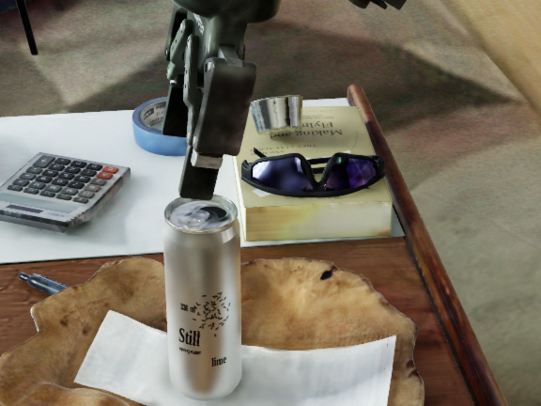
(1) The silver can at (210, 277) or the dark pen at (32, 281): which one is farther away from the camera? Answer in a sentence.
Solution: That would be the dark pen.
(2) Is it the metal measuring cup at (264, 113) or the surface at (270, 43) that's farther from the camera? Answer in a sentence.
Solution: I think the surface at (270, 43).
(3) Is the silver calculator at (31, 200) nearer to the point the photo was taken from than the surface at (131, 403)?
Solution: no
